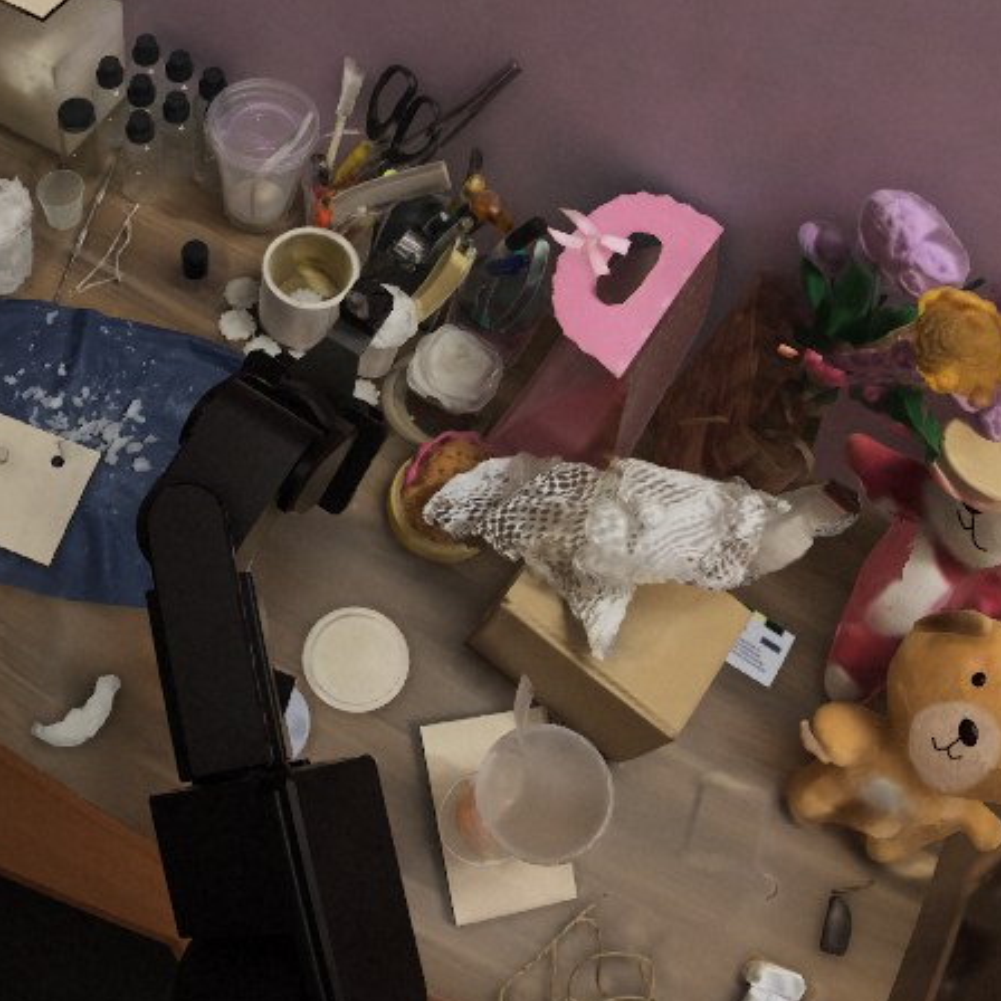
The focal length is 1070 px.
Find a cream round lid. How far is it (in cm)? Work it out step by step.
Pixel: (374, 651)
Endpoints: (302, 660), (408, 660)
Size in the image = 408 - 302 = 106 px
Real size ≈ 8.0 cm
Depth = focal length × real size / size in the image = 1070 × 8.0 / 106 = 80.8 cm
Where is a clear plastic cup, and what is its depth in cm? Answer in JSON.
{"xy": [273, 128], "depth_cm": 82.6}
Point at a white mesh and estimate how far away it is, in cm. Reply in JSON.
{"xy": [751, 537], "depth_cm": 68.4}
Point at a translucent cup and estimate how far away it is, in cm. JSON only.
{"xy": [555, 785], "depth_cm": 65.6}
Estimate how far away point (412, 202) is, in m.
0.855
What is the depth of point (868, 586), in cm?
81.4
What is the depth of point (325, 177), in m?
0.839
